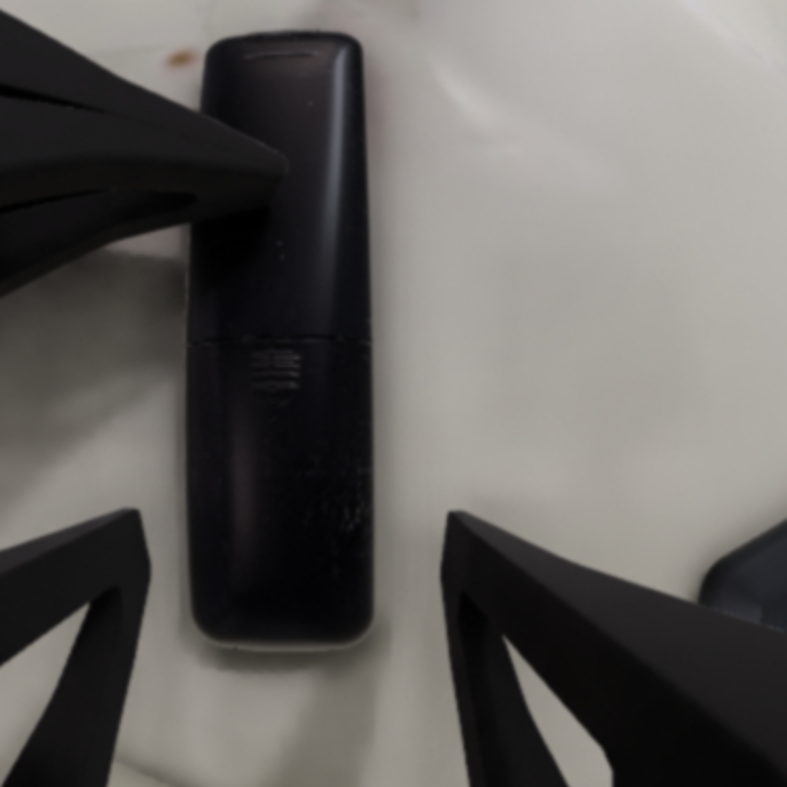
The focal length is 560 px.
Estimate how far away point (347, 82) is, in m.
0.11
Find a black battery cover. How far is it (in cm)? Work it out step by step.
Position in the image: (305, 468)
Opposite edges: (279, 338), (279, 651)
Size in pixels = 651 - 338 = 313 px
Physical size: about 5.9 cm
Depth = focal length * physical size / size in pixels = 560 * 5.9 / 313 = 10.6 cm
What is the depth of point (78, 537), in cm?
6.7
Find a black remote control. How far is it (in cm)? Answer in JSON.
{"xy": [243, 261], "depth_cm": 10.1}
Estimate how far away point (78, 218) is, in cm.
9.3
